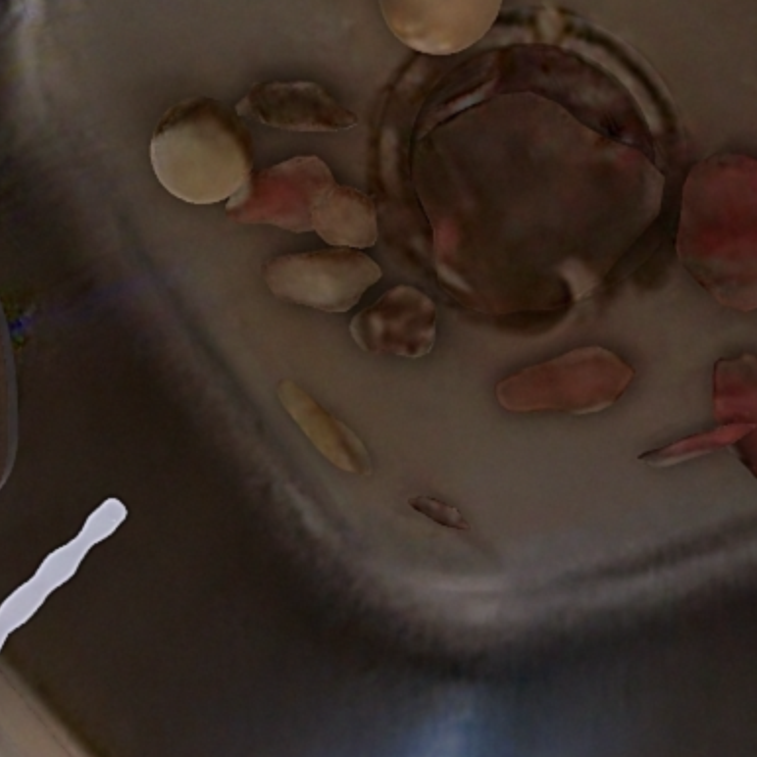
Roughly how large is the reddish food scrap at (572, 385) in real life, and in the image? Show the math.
Actual size: about 5.1 cm
Edge pixels: (508, 410), (627, 364)
Size in pixels = sqrt((627 - 508)^2 + (410 - 364)^2) = 128 px
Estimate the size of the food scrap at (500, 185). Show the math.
Actual size: about 8.4 cm
Edge pixels: (432, 127), (605, 275)
Size in pixels = sqrt((605 - 432)^2 + (275 - 127)^2) = 228 px
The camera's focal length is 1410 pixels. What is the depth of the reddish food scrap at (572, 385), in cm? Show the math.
Distance = focal length * actual size / size in pixels = 1410 * 5.1 / 128 = 56.2 cm
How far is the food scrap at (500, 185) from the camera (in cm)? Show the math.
Distance = focal length * actual size / size in pixels = 1410 * 8.4 / 228 = 51.9 cm
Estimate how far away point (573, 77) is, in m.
0.503
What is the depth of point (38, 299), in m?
0.513
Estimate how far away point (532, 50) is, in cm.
50.0
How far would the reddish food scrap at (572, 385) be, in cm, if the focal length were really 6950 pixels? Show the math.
Distance = focal length * actual size / size in pixels = 6950 * 5.1 / 128 = 276.9 cm
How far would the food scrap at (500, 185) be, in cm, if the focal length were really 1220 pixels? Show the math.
Distance = focal length * actual size / size in pixels = 1220 * 8.4 / 228 = 44.9 cm
